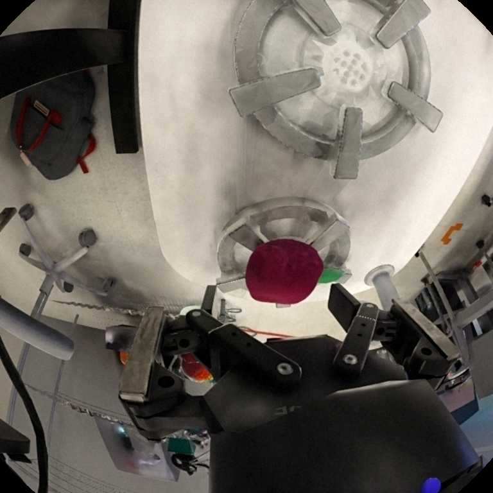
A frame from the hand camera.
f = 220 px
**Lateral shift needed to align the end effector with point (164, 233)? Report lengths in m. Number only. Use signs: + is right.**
-0.094

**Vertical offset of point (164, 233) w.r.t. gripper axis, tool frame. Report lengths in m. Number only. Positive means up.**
0.037

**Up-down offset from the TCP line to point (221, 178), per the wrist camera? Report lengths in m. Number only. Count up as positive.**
0.084

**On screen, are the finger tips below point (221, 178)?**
yes

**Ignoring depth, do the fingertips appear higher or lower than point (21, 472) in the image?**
higher

